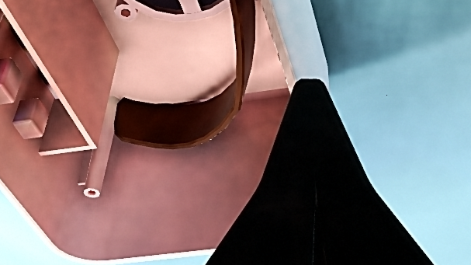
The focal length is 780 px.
Query: What's the remaining forward stroke to the point at column 400, row 211? Measure in inches.
Result: 3.4 inches
Query: sideways offset the point at column 20, row 3 vs gripper
Measure in inches.
Result: Left 2.8 inches
Query: How far sideways must you move the gripper to be aligned with the point at column 400, row 211? Measure in inches.
Result: Right 1.7 inches
Query: Estimate how much forward motion is left before the fingertips draw even with the point at column 20, row 3. Measure in inches.
Result: 2.0 inches
